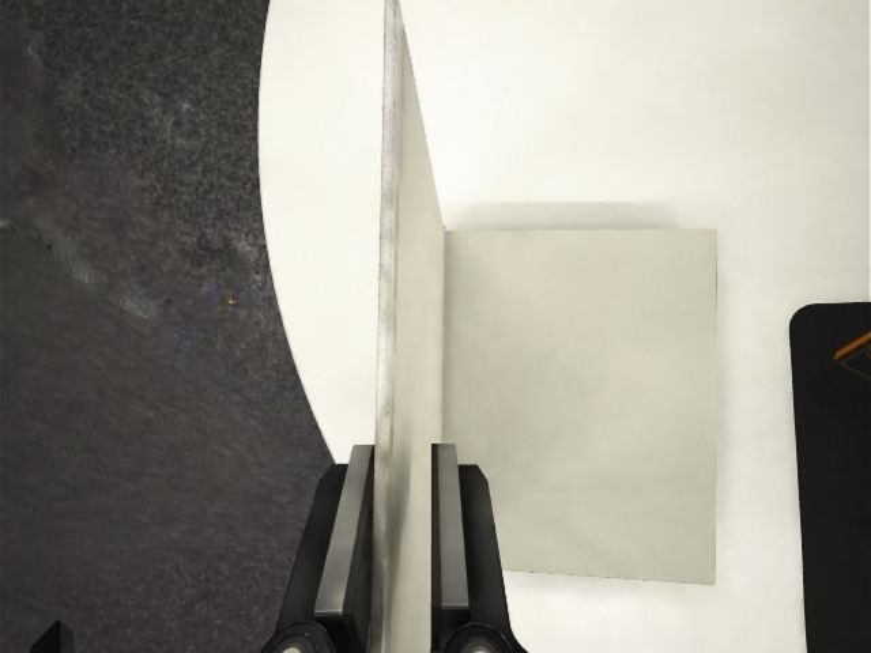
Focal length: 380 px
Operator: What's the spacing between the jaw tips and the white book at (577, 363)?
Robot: About 183 mm
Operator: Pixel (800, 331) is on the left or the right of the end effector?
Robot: Right
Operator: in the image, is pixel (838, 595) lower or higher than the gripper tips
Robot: Lower
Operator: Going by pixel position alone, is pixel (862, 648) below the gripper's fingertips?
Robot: Yes
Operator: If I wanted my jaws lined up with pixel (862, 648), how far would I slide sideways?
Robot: 306 mm to the right
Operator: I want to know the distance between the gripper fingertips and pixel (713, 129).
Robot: About 334 mm
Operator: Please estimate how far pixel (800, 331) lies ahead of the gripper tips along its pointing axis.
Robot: About 161 mm
